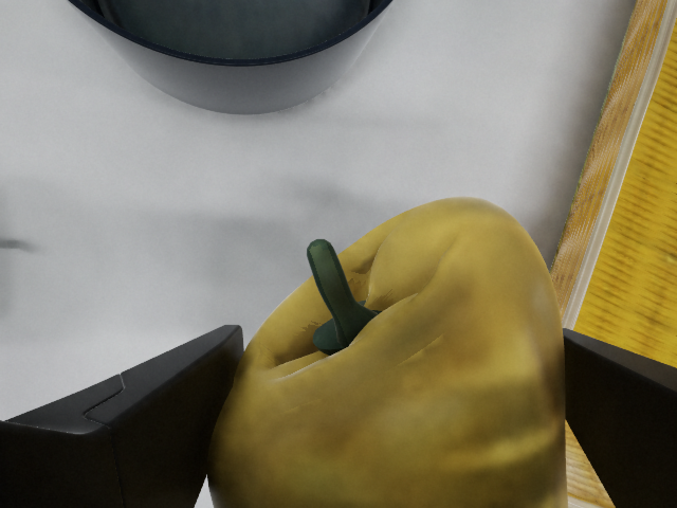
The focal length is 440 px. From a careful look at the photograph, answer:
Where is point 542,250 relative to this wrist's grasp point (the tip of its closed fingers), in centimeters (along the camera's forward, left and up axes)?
(17.1, -11.8, 2.6)

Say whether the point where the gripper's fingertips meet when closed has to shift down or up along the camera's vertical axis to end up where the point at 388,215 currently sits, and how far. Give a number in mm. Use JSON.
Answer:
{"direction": "up", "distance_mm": 46}

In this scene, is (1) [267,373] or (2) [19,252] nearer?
(1) [267,373]

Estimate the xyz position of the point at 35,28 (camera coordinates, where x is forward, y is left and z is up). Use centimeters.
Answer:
(23.2, 16.0, 11.9)

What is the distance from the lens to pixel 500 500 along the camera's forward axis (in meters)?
0.07

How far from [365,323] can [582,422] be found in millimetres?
51

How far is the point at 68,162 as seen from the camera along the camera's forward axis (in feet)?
0.77

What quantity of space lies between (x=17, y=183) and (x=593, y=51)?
35.2 cm

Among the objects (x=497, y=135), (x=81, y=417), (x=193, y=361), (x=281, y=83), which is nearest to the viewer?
(x=81, y=417)

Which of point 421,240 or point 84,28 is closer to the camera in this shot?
point 421,240

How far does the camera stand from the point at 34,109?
0.23m

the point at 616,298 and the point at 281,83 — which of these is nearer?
the point at 281,83

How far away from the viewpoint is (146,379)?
2.88 inches

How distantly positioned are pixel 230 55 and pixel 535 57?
0.19 m

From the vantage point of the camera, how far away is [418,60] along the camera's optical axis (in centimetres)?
26.7

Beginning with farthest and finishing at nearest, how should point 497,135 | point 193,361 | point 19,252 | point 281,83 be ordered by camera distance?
point 497,135 > point 19,252 > point 281,83 > point 193,361

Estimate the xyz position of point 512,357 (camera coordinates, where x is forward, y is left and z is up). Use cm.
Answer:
(7.1, -2.8, -1.7)

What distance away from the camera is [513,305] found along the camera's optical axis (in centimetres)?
7.6

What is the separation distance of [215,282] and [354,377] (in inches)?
7.55

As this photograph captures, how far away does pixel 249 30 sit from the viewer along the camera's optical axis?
24.6 cm

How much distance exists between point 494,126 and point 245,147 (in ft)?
0.50

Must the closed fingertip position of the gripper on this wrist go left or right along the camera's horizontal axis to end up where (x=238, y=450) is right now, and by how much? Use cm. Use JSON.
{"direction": "left", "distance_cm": 2.9}

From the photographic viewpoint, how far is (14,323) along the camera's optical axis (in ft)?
0.76

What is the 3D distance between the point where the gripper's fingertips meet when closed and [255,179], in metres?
0.17

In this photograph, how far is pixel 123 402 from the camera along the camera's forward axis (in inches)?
2.54

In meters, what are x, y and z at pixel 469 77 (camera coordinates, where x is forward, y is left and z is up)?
(0.272, -0.081, 0.109)

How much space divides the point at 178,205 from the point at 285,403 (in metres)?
0.20
